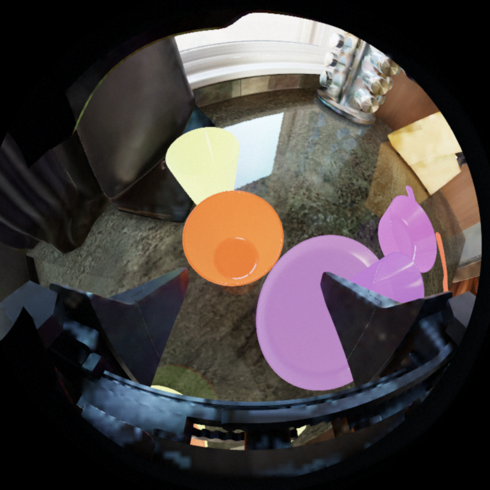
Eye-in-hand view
the yellow cup at pixel 203,155 lateral side relative to the gripper	left
forward TCP travel left to the orange cup at pixel 216,244 (centimeters)	10
the orange knife at pixel 443,256 distance (gripper tips) (centimeters)	41
finger alignment to the purple bowl at pixel 400,219 (centimeters)	26 to the right / 2 up
range to the spot at 155,140 from gripper tips (centimeters)	22
fingertip plane to the purple bowl at pixel 400,219 (centimeters)	14
